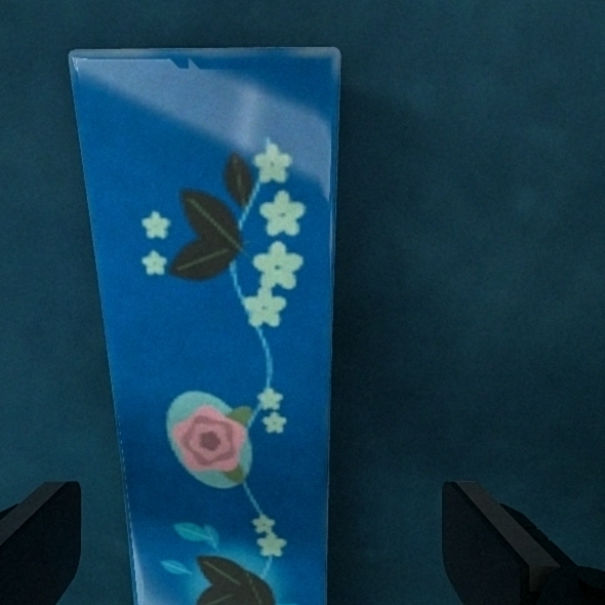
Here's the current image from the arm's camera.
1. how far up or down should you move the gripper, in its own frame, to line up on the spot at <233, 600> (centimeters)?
down: 2.6
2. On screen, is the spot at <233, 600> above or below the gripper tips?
below
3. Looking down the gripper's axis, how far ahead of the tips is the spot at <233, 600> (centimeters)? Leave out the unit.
0.6
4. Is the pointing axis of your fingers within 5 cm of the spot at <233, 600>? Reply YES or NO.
YES
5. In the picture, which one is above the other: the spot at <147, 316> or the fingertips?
the spot at <147, 316>
